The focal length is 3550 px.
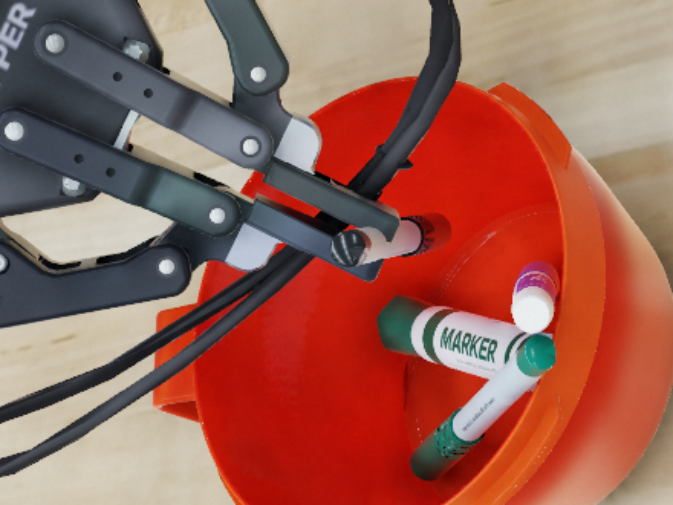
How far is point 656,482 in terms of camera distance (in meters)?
1.02

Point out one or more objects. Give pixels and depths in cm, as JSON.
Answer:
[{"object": "marker", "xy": [372, 244], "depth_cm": 90.9}]

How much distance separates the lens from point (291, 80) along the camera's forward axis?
115.6 centimetres

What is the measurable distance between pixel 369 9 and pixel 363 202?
0.730 feet

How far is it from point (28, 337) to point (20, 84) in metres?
0.29

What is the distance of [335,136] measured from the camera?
1.04 metres

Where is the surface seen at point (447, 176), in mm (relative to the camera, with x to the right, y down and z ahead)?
(33, -23, 1063)

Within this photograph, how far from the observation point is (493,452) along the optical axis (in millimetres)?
1058

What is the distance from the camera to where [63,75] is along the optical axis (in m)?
0.92

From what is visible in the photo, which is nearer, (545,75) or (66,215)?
(545,75)

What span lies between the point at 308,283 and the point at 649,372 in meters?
0.12

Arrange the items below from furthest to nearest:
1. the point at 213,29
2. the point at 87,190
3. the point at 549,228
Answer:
the point at 213,29 → the point at 549,228 → the point at 87,190

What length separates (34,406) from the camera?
3.267ft

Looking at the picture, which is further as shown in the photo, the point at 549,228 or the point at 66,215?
the point at 66,215

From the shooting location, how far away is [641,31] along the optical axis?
1067mm

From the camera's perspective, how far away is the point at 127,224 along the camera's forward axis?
118.9 cm

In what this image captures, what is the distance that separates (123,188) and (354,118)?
0.13 meters

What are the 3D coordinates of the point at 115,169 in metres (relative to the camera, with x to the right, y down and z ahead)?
(-0.057, -0.022, 0.919)
